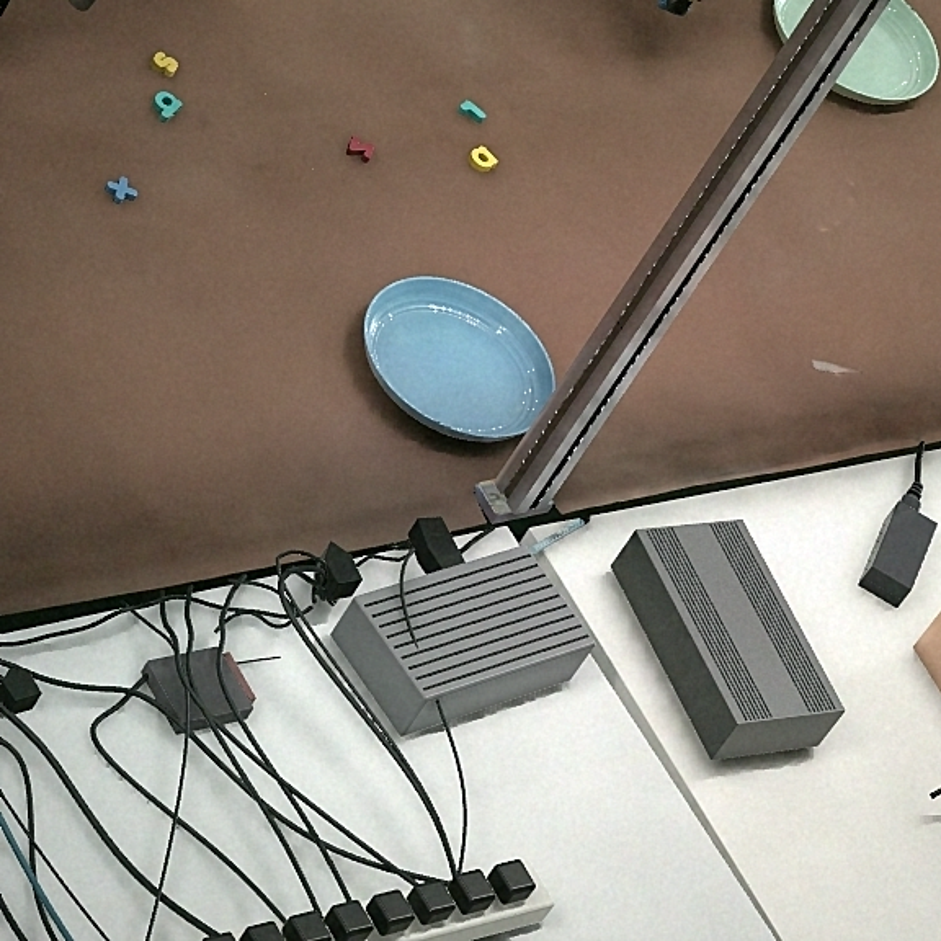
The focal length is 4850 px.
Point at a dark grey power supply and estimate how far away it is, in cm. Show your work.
Pixel: (731, 685)
Edge pixels: (669, 526), (785, 749)
Apparent span = sqrt((785 - 669)^2 + (749 - 526)^2) = 251 px
Real span ≈ 23.7 cm
Depth = focal length * real span / apparent span = 4850 * 23.7 / 251 = 457.9 cm
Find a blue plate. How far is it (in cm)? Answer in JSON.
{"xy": [468, 365], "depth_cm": 462.5}
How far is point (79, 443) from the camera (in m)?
4.34
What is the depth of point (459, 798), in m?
4.28
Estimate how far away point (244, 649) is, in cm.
427.9
